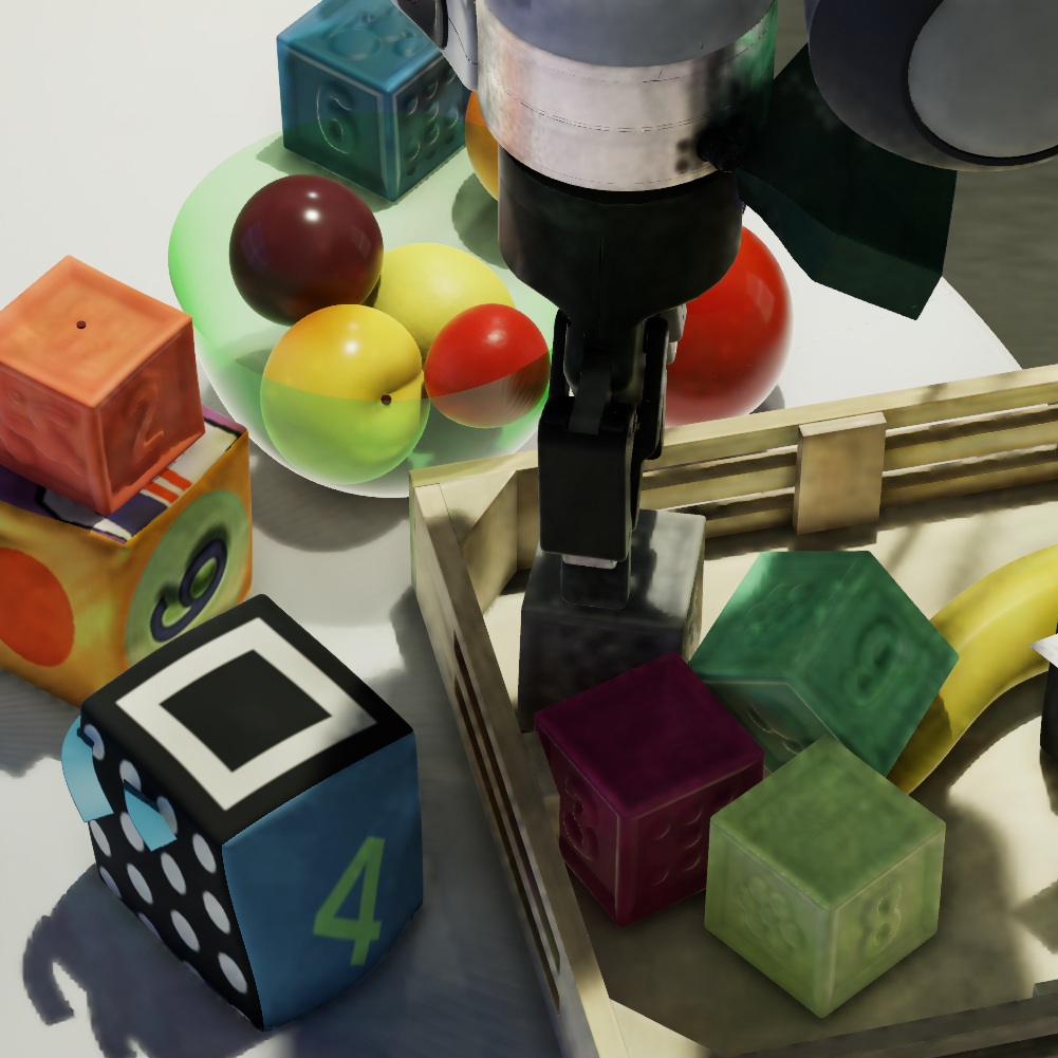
The real width of the large patterned toy cube at pixel (261, 768) is roughly 0.4 feet.
